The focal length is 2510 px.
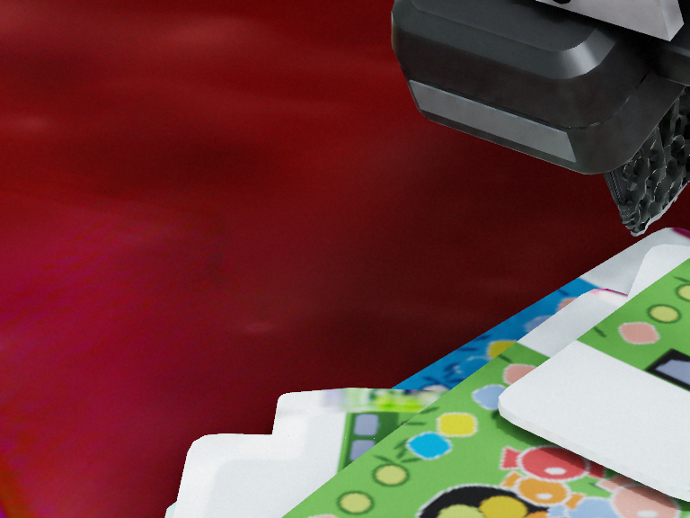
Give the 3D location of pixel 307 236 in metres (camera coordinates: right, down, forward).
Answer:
(-0.008, -0.005, 0.548)

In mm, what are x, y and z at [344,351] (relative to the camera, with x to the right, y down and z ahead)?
(0, 19, 509)

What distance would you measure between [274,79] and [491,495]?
8.00 inches

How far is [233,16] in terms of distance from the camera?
0.64 metres

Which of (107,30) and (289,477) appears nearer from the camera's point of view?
(289,477)

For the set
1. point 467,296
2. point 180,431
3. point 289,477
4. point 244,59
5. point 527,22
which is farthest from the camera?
point 244,59

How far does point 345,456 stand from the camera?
0.46 metres

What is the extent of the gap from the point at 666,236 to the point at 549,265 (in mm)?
25

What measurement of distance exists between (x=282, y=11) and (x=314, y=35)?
1.7 cm

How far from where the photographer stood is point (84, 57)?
0.63 m

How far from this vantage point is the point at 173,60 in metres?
0.62

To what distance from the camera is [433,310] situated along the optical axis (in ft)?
1.71

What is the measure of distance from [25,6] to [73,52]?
3.2 centimetres

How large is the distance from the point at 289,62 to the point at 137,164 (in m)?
0.06

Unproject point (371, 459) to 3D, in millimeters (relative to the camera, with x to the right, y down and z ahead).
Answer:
(5, 35, 441)

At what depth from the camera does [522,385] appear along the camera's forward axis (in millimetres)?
450

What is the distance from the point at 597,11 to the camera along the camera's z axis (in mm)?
367

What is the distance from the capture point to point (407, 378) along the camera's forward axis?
1.639 feet

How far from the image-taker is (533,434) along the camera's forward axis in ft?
1.47

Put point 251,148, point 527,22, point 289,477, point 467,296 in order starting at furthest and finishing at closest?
point 251,148 > point 467,296 > point 289,477 > point 527,22

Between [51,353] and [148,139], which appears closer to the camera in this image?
[51,353]

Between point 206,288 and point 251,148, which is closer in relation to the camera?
point 206,288

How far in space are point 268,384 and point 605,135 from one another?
0.466ft
